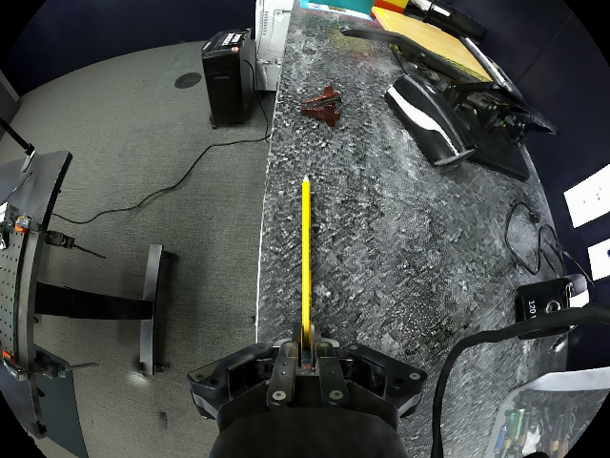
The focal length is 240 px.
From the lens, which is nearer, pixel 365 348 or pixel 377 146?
pixel 365 348

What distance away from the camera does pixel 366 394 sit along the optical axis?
0.094 metres

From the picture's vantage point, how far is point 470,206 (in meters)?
0.289

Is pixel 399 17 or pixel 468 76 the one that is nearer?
pixel 468 76

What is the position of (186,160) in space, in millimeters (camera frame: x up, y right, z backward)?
(390, -680, -1209)

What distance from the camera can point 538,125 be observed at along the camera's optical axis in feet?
0.925

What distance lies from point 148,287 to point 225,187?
0.634 meters

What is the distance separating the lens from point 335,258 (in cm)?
23.6

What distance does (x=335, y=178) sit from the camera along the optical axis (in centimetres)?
26.8

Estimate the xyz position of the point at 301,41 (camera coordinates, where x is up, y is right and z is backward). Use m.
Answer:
(0.377, -0.007, -0.376)

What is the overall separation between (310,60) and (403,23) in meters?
0.344

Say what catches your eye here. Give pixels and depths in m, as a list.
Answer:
- dark red staple remover (331, 97): 0.287 m
- yellow pencil (306, 238): 0.214 m

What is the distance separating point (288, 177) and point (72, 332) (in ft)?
4.947

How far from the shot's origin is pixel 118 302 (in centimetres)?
59.9

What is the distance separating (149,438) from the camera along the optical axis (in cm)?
67.6

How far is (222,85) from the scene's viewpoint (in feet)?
3.392

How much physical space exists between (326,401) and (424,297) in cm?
19.4

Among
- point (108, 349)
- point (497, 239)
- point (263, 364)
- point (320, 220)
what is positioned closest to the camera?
point (263, 364)
